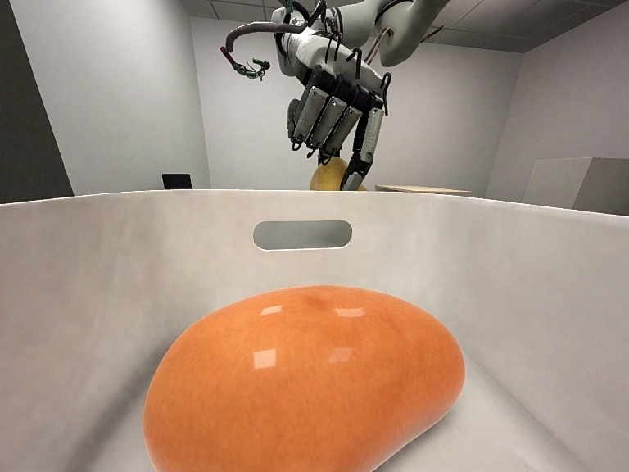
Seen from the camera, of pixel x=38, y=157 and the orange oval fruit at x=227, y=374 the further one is pixel x=38, y=157.
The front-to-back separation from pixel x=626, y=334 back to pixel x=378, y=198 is 7.9 cm.
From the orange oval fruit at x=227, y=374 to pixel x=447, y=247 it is 14.2 cm.
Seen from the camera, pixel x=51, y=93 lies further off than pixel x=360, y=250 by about 89.4 cm.
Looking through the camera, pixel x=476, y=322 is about 11.3 cm away.
